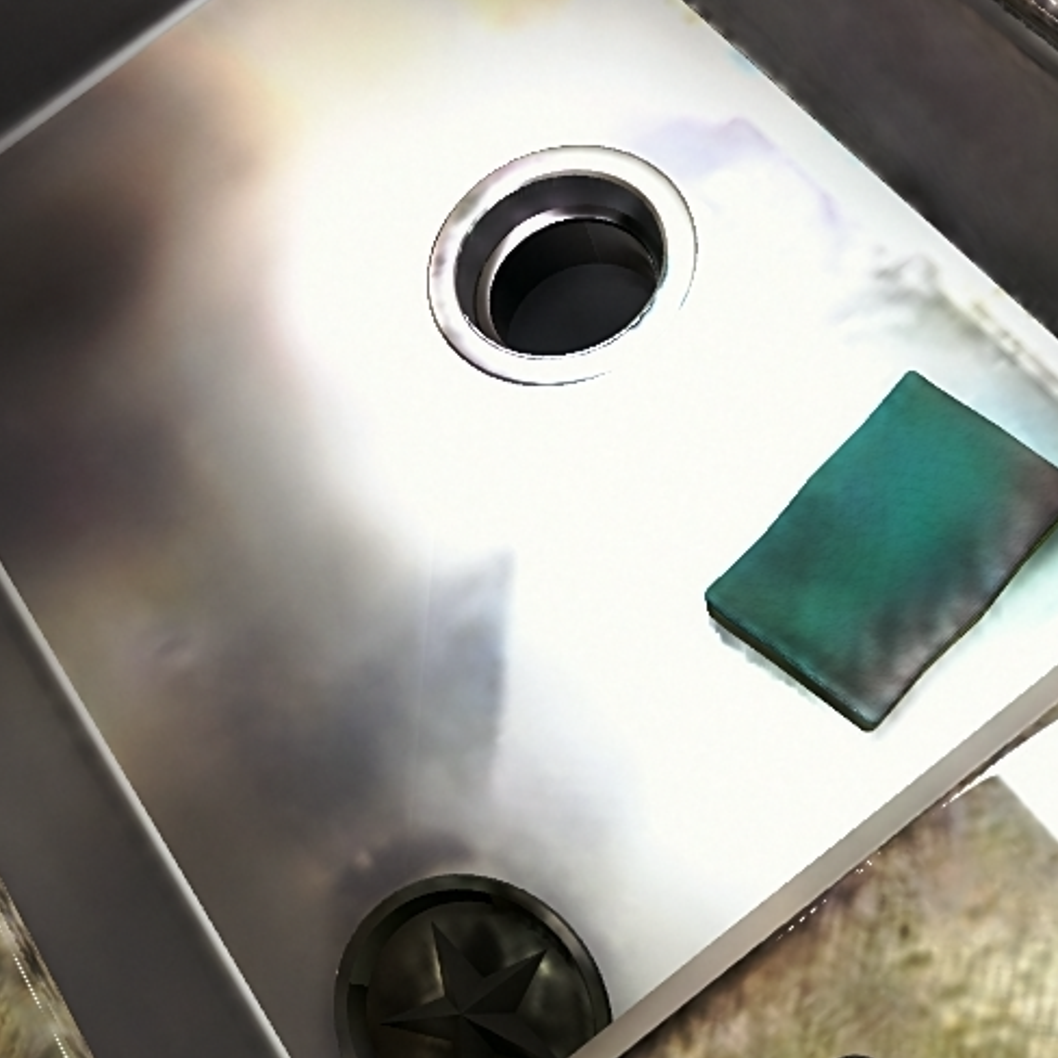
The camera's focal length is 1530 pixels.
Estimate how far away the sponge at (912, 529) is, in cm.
53.3
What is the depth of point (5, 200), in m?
0.693
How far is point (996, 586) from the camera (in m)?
0.512
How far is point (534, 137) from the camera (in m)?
0.643
